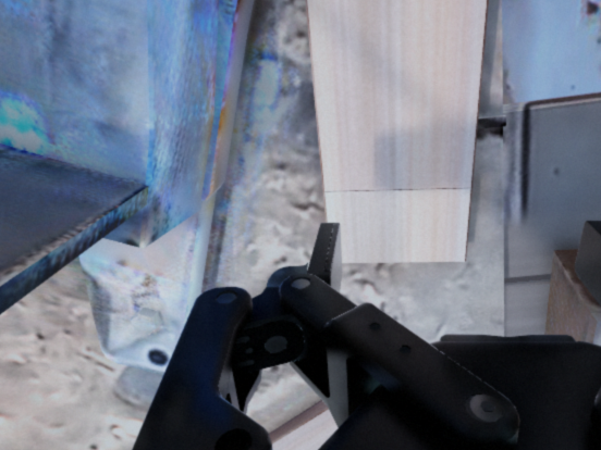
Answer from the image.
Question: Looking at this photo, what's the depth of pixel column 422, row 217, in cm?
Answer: 22.2

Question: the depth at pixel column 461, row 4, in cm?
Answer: 17.3

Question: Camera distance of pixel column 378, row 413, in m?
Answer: 0.078

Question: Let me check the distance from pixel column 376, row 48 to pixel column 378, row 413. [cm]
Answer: 15.8

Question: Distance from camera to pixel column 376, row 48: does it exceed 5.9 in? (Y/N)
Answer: Y

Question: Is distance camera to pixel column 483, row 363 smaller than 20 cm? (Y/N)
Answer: Y

